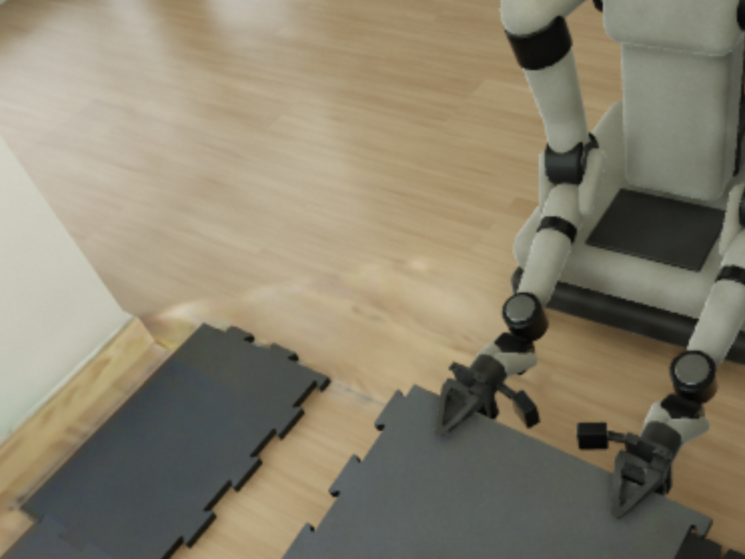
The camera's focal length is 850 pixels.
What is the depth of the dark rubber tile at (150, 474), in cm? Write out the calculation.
Physical span ~ 45.7 cm
Opposite edges: (92, 544), (259, 346)
Apparent span = sqrt((259 - 92)**2 + (544 - 346)**2) = 259 px
Distance from the camera = focal length * physical span / apparent span = 850 * 45.7 / 259 = 150.0 cm
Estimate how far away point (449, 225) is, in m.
1.81
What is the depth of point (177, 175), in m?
2.10
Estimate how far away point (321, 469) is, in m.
1.45
